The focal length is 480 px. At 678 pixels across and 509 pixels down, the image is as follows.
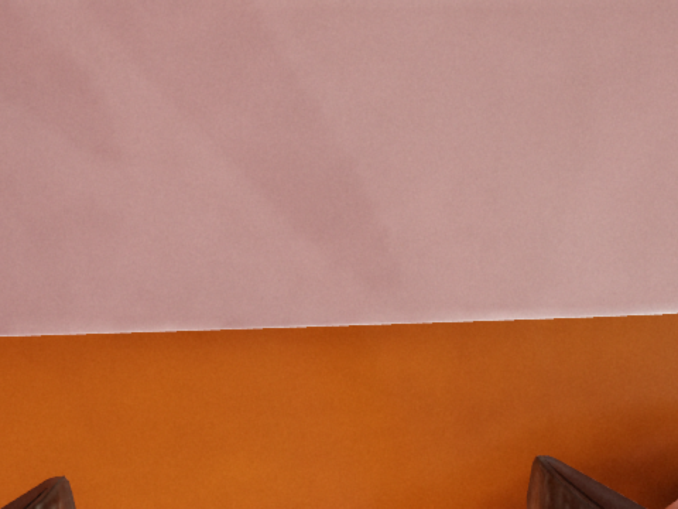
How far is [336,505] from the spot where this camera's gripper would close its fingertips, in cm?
8.7

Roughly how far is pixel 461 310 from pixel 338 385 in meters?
0.07

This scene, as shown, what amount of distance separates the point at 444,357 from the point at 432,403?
17 mm

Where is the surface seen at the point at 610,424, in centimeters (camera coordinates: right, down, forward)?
(9.2, 5.8, 17.0)

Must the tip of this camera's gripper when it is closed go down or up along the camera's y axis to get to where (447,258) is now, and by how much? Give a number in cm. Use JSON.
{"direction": "up", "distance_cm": 4.4}

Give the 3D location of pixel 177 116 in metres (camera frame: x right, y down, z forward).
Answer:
(-0.030, -0.026, 0.088)

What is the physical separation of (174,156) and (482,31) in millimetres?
61

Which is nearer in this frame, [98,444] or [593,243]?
[593,243]

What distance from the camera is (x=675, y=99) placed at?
9.6cm

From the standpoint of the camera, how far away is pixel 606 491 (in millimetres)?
78

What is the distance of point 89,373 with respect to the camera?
5.70 inches

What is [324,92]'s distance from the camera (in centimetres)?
9.0

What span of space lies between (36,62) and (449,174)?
79mm

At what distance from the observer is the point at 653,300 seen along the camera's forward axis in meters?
0.10

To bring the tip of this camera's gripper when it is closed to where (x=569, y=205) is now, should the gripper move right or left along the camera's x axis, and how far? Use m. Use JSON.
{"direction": "right", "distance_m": 0.053}

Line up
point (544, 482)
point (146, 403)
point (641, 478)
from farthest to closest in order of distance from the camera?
point (641, 478), point (146, 403), point (544, 482)

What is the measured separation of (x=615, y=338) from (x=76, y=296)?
6.26 inches

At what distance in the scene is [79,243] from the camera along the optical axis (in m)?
0.09

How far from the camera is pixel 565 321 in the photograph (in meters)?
0.16

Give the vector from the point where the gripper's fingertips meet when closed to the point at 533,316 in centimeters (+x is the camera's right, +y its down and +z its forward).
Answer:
(4.8, -3.2, 1.6)

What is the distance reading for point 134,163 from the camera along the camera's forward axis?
0.09 metres

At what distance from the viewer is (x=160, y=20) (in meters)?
0.08

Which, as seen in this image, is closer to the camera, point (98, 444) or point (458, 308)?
point (458, 308)

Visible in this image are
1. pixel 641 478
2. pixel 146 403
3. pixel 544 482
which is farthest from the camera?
pixel 641 478

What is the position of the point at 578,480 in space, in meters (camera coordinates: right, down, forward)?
(0.040, 0.037, 0.083)

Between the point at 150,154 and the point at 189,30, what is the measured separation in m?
0.02

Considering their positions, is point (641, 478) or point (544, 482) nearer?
point (544, 482)
